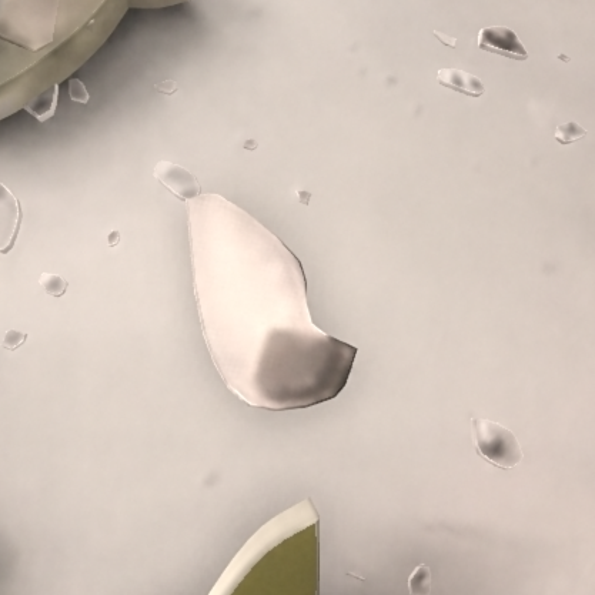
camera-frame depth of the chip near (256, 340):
12 cm.
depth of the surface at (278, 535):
9 cm.
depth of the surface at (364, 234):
13 cm.
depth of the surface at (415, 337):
13 cm.
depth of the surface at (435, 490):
13 cm.
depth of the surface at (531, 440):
13 cm.
